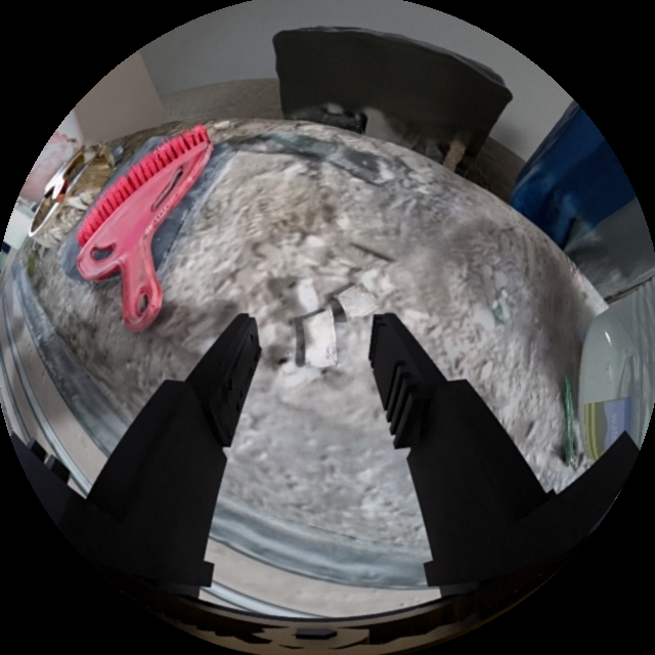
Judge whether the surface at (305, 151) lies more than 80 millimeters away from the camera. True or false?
True.
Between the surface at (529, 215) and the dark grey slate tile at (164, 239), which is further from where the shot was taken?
The surface at (529, 215).
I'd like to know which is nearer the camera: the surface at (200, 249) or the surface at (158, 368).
The surface at (158, 368).
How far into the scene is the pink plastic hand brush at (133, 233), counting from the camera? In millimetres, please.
About 129 millimeters.
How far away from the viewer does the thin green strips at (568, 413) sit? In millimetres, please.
About 113 millimeters.
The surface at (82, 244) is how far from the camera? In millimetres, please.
About 126 millimeters.
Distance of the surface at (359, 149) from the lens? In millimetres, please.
About 160 millimeters.
